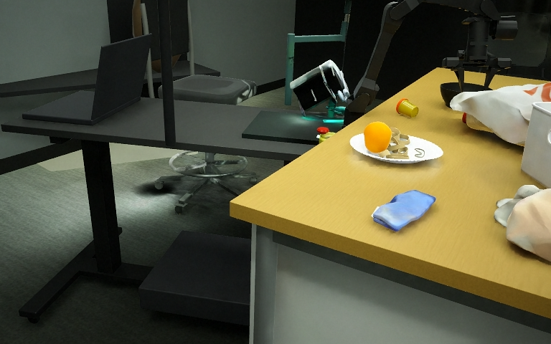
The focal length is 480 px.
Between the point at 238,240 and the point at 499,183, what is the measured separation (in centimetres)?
125.5

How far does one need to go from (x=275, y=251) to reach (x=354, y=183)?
226mm

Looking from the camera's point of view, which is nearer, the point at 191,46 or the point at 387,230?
the point at 387,230

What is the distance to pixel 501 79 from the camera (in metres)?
2.141

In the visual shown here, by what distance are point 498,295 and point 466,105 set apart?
2.454 ft

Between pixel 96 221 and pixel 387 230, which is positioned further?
pixel 96 221

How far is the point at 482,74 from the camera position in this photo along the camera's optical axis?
7.398ft

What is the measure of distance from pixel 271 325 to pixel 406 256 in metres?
0.376

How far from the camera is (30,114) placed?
1609 millimetres

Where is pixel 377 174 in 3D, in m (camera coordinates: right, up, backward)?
(0.227, -0.006, -1.063)

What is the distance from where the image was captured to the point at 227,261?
1.930 metres

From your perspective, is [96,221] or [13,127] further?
[96,221]

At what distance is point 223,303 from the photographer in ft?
5.587

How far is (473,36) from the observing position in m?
1.404

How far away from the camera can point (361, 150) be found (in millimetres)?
1157

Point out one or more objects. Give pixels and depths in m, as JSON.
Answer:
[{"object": "laptop", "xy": [120, 91], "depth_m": 1.695}, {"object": "blue cloth", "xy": [406, 211], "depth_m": 0.866}, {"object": "white plate", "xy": [356, 143], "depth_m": 1.204}, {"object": "orange toy fruit", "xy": [380, 135], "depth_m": 1.136}]

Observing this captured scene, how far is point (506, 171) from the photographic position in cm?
110.9

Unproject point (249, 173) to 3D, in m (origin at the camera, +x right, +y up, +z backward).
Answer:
(-0.165, -0.011, -3.014)
